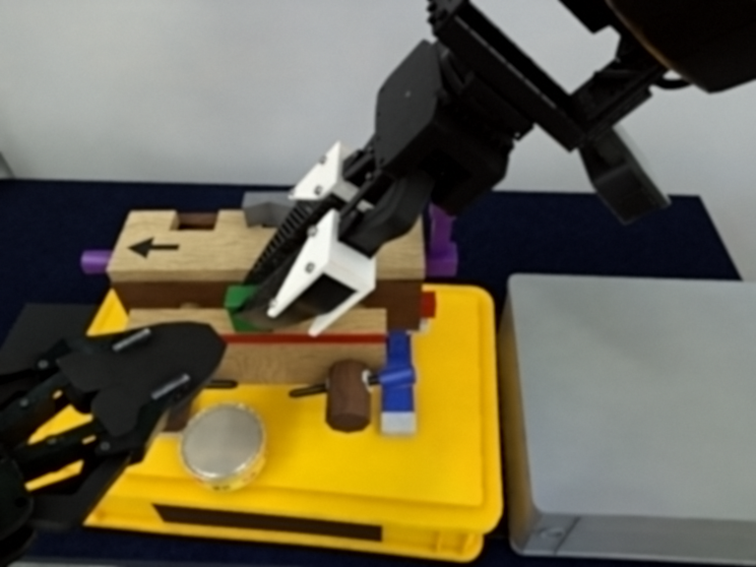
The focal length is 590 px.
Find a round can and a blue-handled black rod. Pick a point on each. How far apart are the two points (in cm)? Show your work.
Round can: at (233, 453), depth ≈ 51.6 cm
Blue-handled black rod: at (397, 375), depth ≈ 44.8 cm
Difference in the image plane ≈ 16.2 cm
Depth difference = 51.6 − 44.8 = 6.8 cm
Straight-line distance = √(difference in the image plane² + depth difference²) = √(16.2² + 6.8²) = 17.6 cm
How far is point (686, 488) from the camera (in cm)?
52.0
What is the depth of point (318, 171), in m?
0.40
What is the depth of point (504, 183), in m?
1.04
